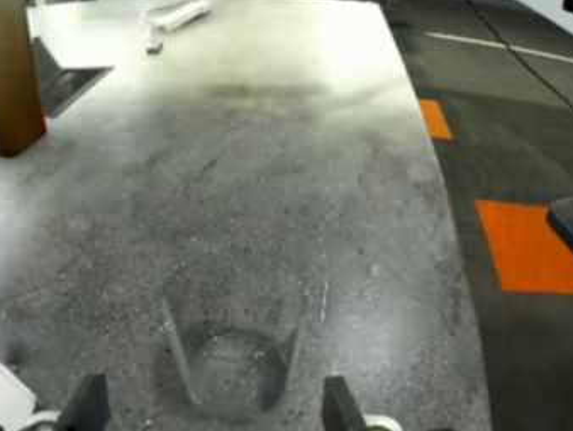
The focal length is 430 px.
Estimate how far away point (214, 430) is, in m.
0.247
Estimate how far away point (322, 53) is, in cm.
82.5
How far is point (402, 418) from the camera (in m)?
0.242
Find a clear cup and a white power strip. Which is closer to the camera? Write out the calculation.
Clear cup: pixel (263, 299), depth ≈ 27.9 cm
White power strip: pixel (187, 14), depth ≈ 105.4 cm
Compare the depths: 27.9 < 105.4
Answer: clear cup
